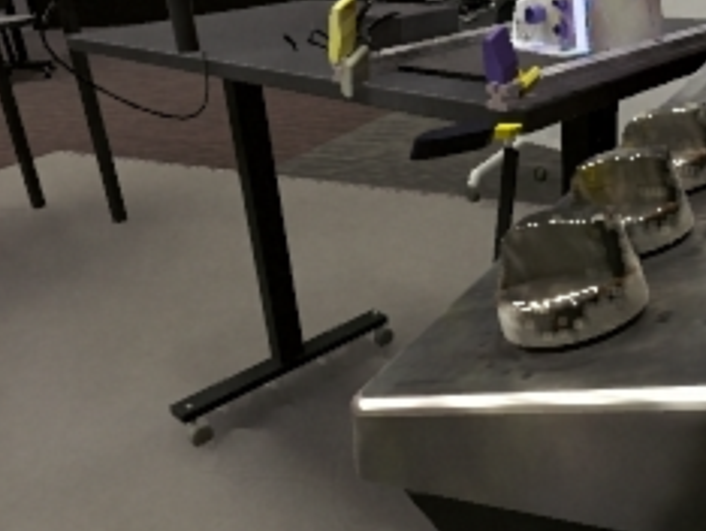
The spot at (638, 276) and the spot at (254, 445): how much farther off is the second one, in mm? Roughly 1548 millimetres.
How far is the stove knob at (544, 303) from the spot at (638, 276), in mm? About 33 millimetres apart.
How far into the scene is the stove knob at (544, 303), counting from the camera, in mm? Approximately 235 millimetres.
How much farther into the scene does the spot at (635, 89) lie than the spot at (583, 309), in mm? Roughly 592 millimetres.
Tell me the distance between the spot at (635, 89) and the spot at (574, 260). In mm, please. 660 millimetres or so.
